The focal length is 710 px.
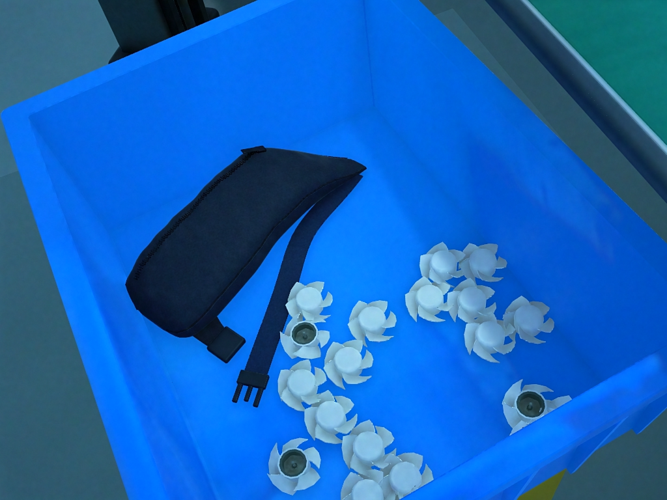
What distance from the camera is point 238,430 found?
0.605 metres

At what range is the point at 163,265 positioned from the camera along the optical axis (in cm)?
64.6

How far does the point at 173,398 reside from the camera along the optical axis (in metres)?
0.612

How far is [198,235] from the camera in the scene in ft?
2.150

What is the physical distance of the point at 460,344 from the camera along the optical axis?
2.045 ft

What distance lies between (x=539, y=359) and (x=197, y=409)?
29.9 cm

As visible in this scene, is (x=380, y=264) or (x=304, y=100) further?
(x=304, y=100)

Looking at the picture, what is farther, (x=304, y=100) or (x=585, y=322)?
(x=304, y=100)

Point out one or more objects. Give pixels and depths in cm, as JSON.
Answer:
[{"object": "fan blade", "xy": [298, 465], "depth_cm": 57.3}, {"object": "black waist bag", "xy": [167, 269], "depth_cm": 64.3}]

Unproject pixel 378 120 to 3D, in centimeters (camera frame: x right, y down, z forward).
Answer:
(4.9, -14.4, 78.6)

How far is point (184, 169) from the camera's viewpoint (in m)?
0.732

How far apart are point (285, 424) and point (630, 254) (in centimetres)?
31.0

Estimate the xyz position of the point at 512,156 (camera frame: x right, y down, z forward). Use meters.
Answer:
(0.140, -0.073, 0.551)

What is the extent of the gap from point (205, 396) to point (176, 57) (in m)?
0.302

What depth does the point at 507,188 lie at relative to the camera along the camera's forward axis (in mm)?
584

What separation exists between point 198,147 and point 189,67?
9.7cm

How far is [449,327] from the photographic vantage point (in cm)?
63.4
